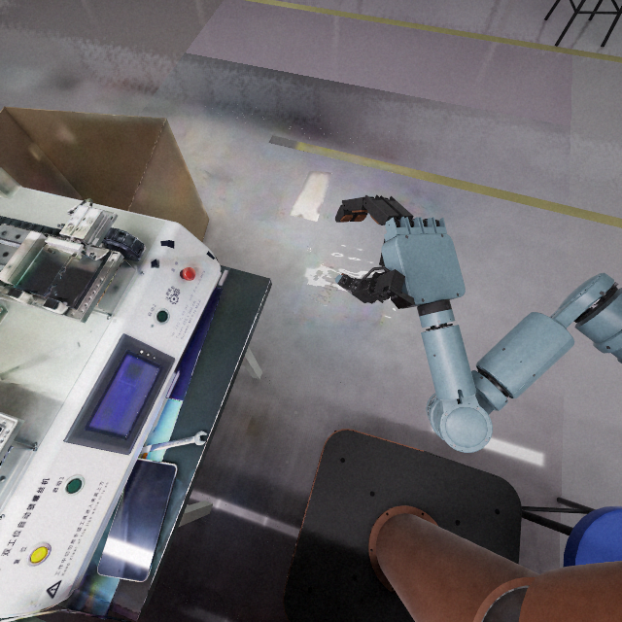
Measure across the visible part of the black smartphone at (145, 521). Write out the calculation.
True size ≈ 7.1 cm
Edge pixels: (115, 513), (163, 526)
Apparent size = √((163 - 115)² + (526 - 513)²) = 50 px
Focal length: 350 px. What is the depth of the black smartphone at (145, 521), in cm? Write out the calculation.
Depth = focal length × true size / apparent size = 350 × 7.1 / 50 = 49.7 cm
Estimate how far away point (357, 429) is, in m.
1.24
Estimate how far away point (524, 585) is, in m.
0.37
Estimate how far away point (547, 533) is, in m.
1.11
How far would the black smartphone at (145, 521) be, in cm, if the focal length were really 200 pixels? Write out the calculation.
Depth = focal length × true size / apparent size = 200 × 7.1 / 50 = 28.4 cm
